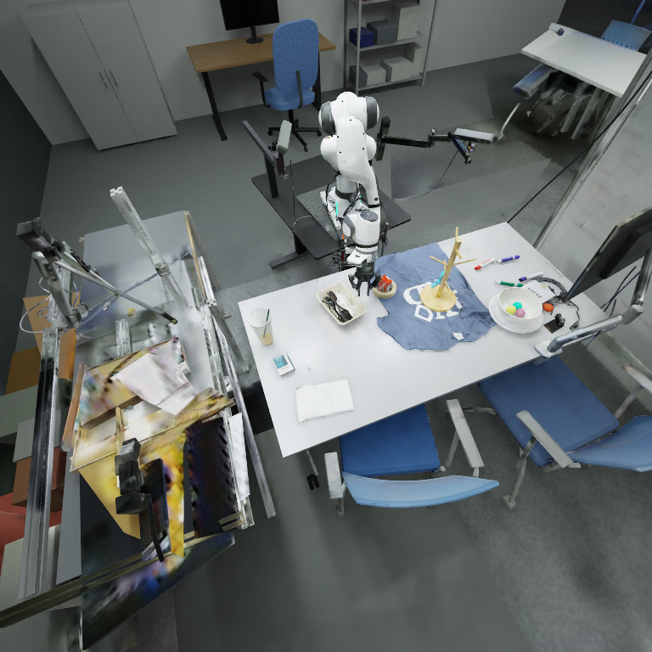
Prompt: How far from the camera would you say the white napkin seen at (339, 396) is?
(a) 76 centimeters
(b) 44 centimeters
(c) 132 centimeters
(d) 229 centimeters
Response: c

Prompt: Now find how far the chair seen at (373, 447) is from the white napkin seen at (339, 396).
(a) 125 centimeters
(b) 66 centimeters
(c) 35 centimeters
Response: c

Prompt: Which is closer to where the photo was taken from, the chair seen at (373, 447) or pixel (345, 165)?
(a) pixel (345, 165)
(b) the chair seen at (373, 447)
Response: a

Prompt: Find which of pixel (562, 266) and pixel (92, 356) lies farther from the camera.
(a) pixel (562, 266)
(b) pixel (92, 356)
Response: a

Prompt: Given pixel (424, 482) and pixel (398, 453), return the one closer to the camera.
(a) pixel (398, 453)
(b) pixel (424, 482)
Response: b

